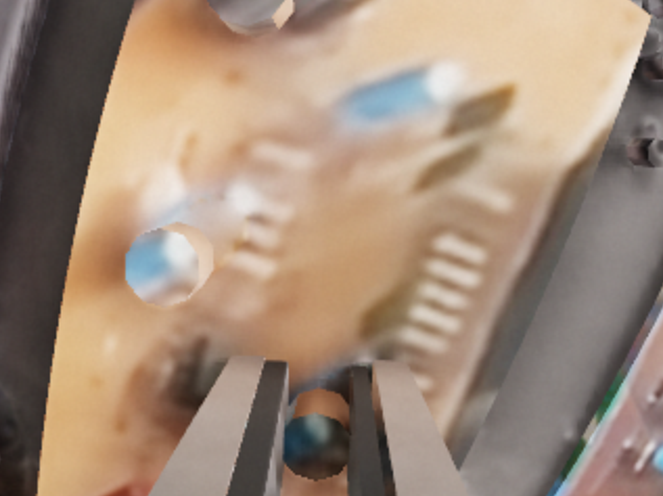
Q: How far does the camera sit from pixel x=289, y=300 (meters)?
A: From the lens, pixel x=289, y=300 is about 0.076 m away.
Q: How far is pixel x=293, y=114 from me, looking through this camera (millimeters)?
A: From the viewpoint of this photo, pixel x=293, y=114 is 72 mm away.
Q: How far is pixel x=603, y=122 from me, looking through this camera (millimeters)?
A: Pixel x=603, y=122 lies at roughly 73 mm from the camera.
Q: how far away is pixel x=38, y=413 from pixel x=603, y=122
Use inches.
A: Pixel x=38, y=413 lies at a distance from pixel x=603, y=122 of about 4.0 in.
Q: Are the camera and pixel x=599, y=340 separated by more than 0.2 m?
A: No
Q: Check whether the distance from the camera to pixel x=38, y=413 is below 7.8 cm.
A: No
